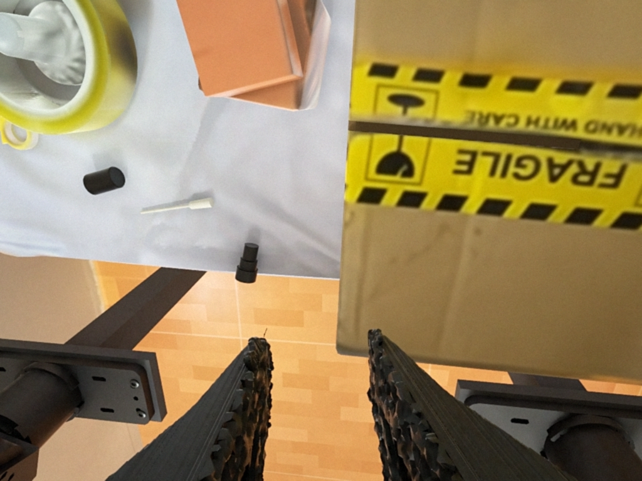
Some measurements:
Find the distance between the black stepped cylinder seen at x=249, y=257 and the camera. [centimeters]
30.2 cm
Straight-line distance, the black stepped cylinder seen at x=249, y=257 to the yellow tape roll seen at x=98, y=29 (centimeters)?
18.5 cm
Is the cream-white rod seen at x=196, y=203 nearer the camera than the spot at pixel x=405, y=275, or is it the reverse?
the spot at pixel x=405, y=275
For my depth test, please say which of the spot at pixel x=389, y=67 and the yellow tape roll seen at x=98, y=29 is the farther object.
the yellow tape roll seen at x=98, y=29
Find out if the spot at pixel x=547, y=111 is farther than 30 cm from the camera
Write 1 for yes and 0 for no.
0
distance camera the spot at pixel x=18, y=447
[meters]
0.287 m
